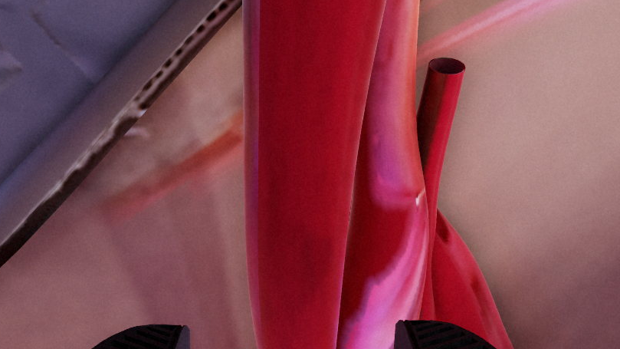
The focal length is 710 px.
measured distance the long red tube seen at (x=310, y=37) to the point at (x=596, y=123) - 124 mm
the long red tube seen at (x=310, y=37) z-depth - 114 mm
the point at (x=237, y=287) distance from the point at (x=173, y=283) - 19 mm
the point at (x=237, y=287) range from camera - 213 mm
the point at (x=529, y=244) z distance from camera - 226 mm
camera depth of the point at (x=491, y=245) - 223 mm
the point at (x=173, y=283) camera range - 208 mm
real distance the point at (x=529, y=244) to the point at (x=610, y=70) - 60 mm
